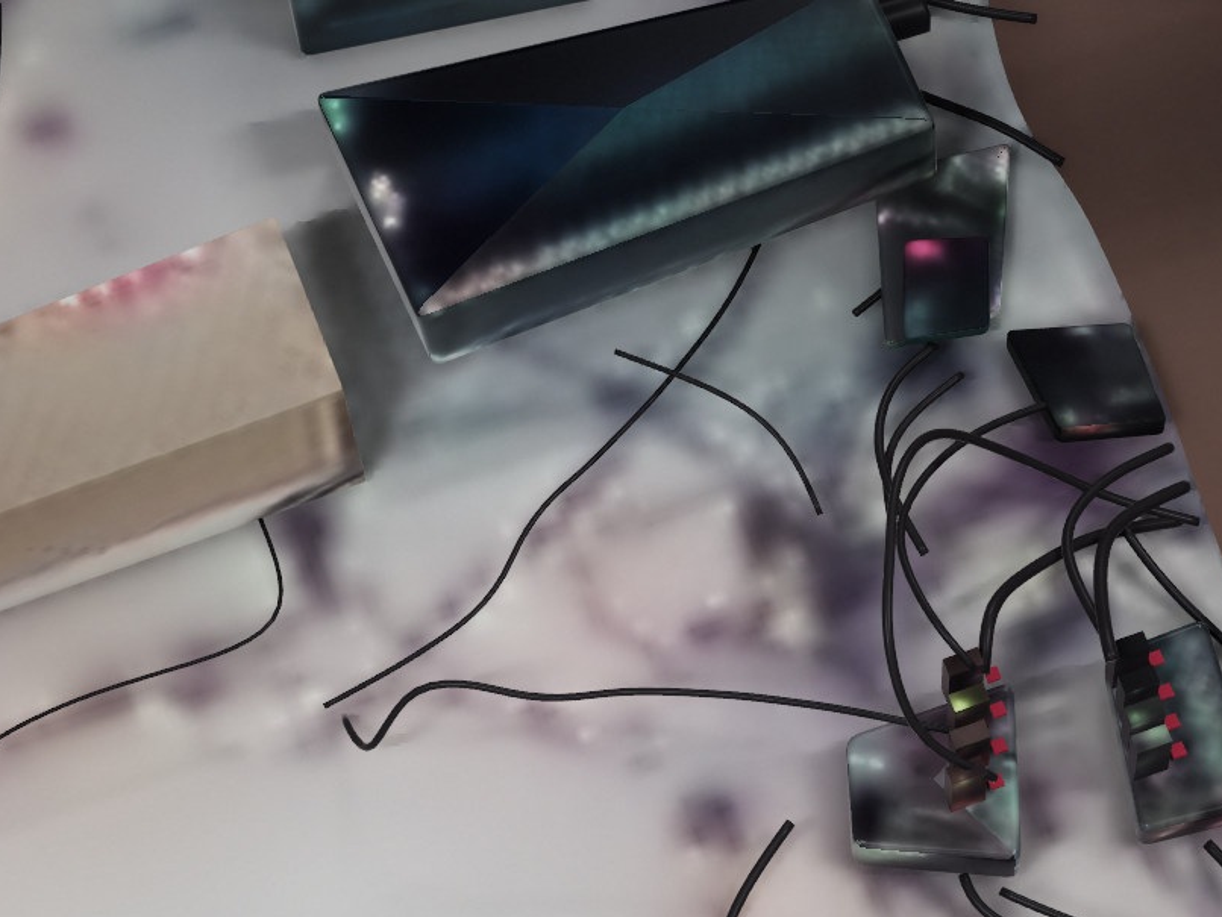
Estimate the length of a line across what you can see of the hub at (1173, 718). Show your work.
Physical size ≈ 8.9 cm
Edges: (1154, 636), (1201, 831)
Apparent size = √((1201 - 1154)² + (831 - 636)²) = 201 px
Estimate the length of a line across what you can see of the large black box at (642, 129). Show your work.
Physical size ≈ 24.9 cm
Edges: (371, 231), (894, 36)
Apparent size = √((894 - 371)² + (231 - 36)²) = 558 px
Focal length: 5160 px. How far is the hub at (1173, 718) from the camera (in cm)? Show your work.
Distance = focal length · physical size / apparent size = 5160 · 8.9 / 201 = 228.5 cm
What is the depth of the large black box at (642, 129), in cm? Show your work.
Distance = focal length · physical size / apparent size = 5160 · 24.9 / 558 = 230.3 cm
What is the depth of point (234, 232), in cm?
224.3
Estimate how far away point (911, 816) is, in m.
2.22
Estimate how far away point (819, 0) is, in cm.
231.0
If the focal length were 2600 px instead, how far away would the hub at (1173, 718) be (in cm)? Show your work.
Distance = focal length · physical size / apparent size = 2600 · 8.9 / 201 = 115.1 cm
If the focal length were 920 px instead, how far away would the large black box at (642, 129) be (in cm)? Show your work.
Distance = focal length · physical size / apparent size = 920 · 24.9 / 558 = 41.1 cm
